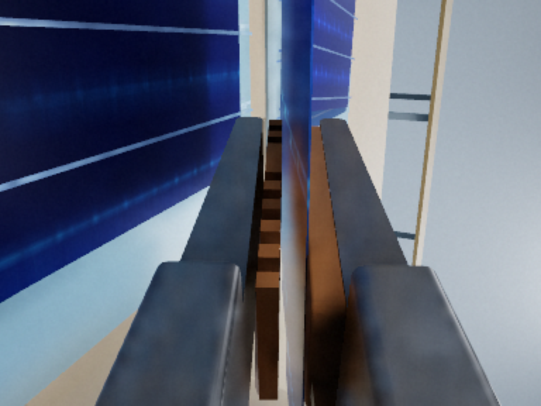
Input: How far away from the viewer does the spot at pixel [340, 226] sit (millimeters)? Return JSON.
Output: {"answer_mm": 48}
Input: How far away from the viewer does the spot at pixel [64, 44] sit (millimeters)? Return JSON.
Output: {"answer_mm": 122}
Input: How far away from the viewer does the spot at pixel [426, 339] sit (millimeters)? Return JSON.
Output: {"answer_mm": 30}
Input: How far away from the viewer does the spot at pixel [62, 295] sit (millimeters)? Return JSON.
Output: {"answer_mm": 151}
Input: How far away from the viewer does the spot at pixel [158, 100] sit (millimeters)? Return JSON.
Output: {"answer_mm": 163}
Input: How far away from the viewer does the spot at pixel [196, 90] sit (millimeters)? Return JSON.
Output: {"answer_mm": 185}
